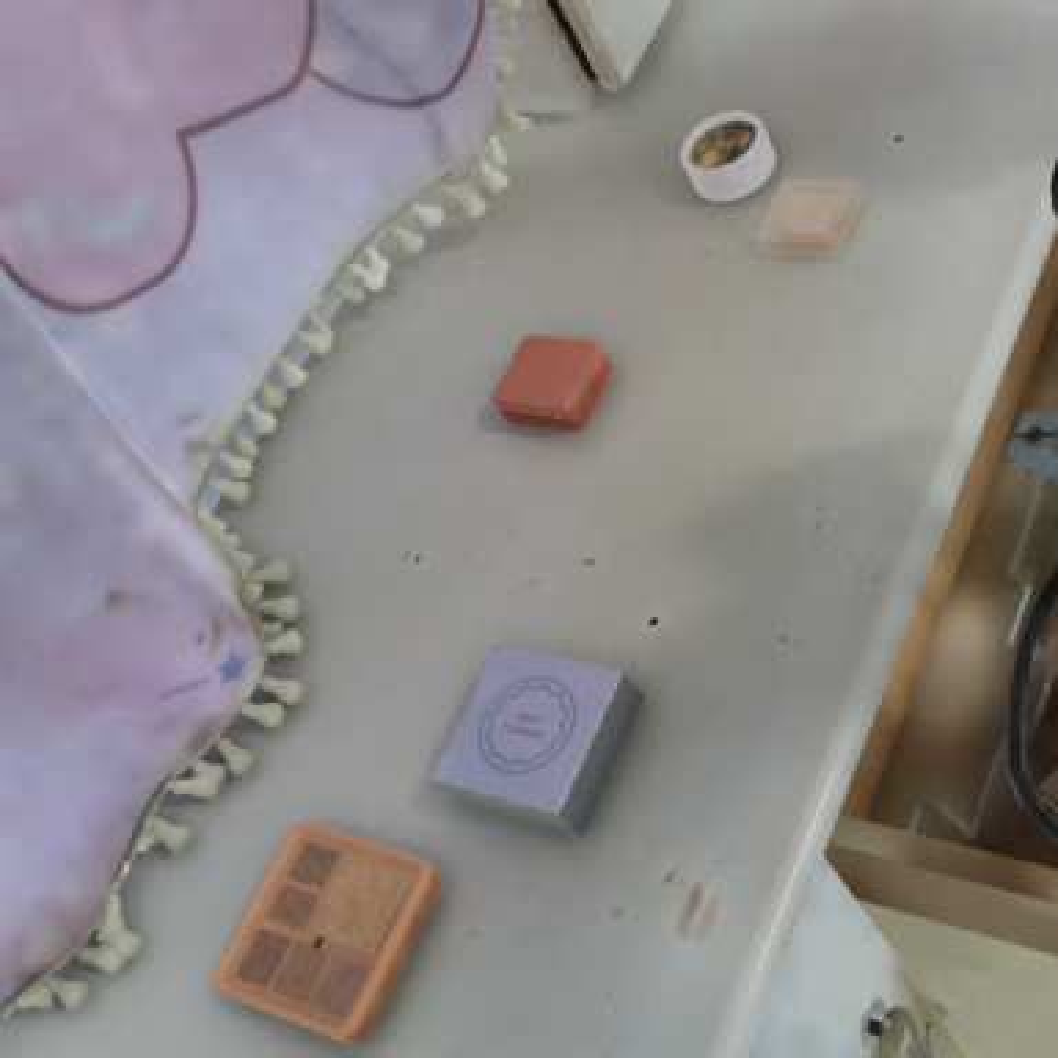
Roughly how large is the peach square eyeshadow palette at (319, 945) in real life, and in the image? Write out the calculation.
Real size ≈ 7.4 cm
Edge pixels: (283, 1019), (371, 843)
Size in pixels = √((371 - 283)² + (1019 - 843)²) = 197 px
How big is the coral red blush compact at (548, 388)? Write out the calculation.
Real size ≈ 4.7 cm
Edge pixels: (530, 426), (574, 339)
Size in pixels = √((574 - 530)² + (426 - 339)²) = 97 px
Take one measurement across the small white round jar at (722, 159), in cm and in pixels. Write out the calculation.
Real size ≈ 4.4 cm
Edge pixels: (689, 176), (768, 136)
Size in pixels = √((768 - 689)² + (176 - 136)²) = 89 px
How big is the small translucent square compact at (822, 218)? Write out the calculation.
Real size ≈ 4.4 cm
Edge pixels: (766, 215), (853, 220)
Size in pixels = √((853 - 766)² + (220 - 215)²) = 87 px
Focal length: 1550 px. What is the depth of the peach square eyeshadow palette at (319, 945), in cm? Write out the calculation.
Distance from the camera = focal length × real size / size in pixels = 1550 × 7.4 / 197 = 58.2 cm
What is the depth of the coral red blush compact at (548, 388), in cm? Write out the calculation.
Distance from the camera = focal length × real size / size in pixels = 1550 × 4.7 / 97 = 75.1 cm
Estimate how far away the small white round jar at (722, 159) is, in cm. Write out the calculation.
Distance from the camera = focal length × real size / size in pixels = 1550 × 4.4 / 89 = 76.6 cm
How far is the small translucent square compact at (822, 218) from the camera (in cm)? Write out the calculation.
Distance from the camera = focal length × real size / size in pixels = 1550 × 4.4 / 87 = 78.4 cm
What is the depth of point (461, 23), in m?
0.756
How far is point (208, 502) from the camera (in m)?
0.796
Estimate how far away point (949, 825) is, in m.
0.720
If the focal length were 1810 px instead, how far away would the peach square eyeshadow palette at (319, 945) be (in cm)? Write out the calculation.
Distance from the camera = focal length × real size / size in pixels = 1810 × 7.4 / 197 = 68.0 cm
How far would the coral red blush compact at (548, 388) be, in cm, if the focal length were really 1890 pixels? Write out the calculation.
Distance from the camera = focal length × real size / size in pixels = 1890 × 4.7 / 97 = 91.6 cm
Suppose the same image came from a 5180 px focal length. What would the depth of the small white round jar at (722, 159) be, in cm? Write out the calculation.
Distance from the camera = focal length × real size / size in pixels = 5180 × 4.4 / 89 = 256.1 cm
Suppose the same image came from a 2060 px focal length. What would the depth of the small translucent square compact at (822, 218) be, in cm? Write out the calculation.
Distance from the camera = focal length × real size / size in pixels = 2060 × 4.4 / 87 = 104.2 cm
